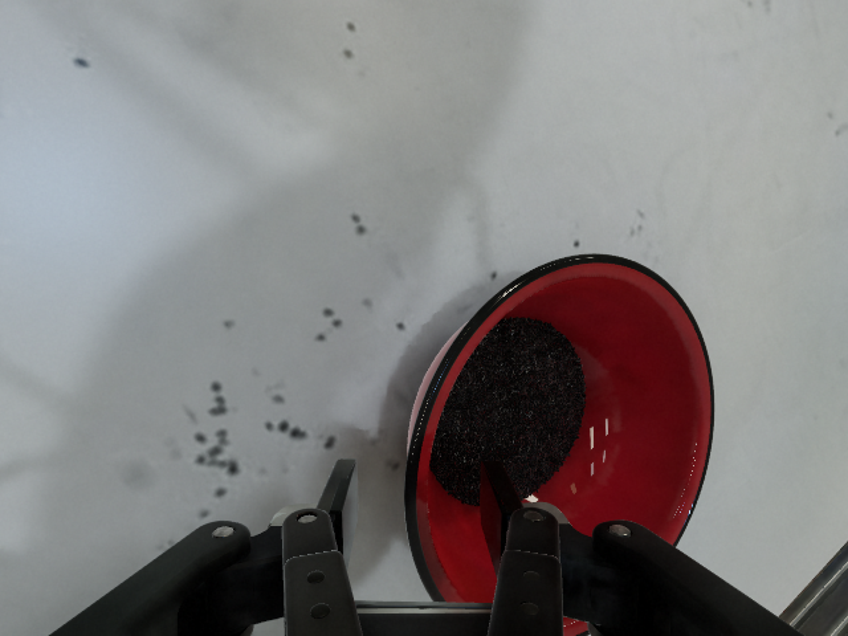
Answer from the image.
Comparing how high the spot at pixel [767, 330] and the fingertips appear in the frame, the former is higher.
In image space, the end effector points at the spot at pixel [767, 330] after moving up.
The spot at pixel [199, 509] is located 0.085 m from the end effector's fingertips.
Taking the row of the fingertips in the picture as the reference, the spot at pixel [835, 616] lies below it.
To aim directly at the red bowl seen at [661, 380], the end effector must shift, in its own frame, up.
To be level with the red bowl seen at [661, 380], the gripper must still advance 0.064 m.
